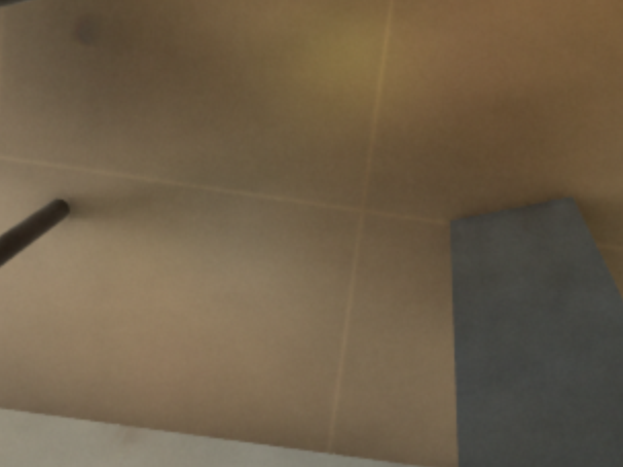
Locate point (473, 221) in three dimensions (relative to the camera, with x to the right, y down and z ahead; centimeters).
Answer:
(17.4, -1.3, 123.3)

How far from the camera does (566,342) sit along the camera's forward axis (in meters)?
0.83

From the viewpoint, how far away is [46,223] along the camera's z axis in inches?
48.25

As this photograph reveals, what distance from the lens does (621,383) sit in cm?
73.9

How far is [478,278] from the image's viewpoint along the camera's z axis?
40.62 inches

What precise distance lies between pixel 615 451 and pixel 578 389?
0.10 metres

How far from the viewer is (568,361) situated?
0.80 m

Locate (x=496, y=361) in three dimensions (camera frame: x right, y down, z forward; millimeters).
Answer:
(133, 92, 831)

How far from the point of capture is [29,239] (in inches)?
46.35

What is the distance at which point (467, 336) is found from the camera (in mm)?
895

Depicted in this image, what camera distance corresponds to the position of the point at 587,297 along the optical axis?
915 millimetres

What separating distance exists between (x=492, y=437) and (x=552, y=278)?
0.981ft

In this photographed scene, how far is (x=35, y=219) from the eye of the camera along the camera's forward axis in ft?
3.98

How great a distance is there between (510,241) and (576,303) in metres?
0.22

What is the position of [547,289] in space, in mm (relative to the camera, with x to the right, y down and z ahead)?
(197, 47, 958)
